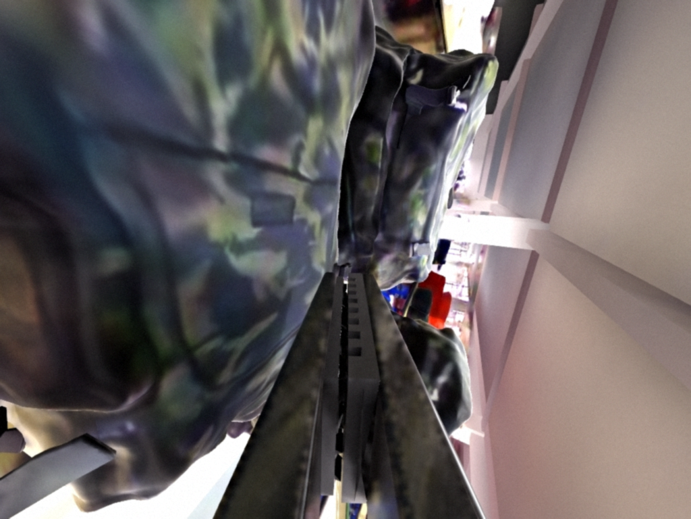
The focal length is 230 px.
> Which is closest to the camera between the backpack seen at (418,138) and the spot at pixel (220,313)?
The spot at pixel (220,313).
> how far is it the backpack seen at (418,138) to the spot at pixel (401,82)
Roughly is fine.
9 cm.
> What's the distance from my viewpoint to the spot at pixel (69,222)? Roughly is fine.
8 cm.
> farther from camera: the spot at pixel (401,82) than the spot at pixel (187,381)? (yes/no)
Yes.
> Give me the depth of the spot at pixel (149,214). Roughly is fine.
11 cm.
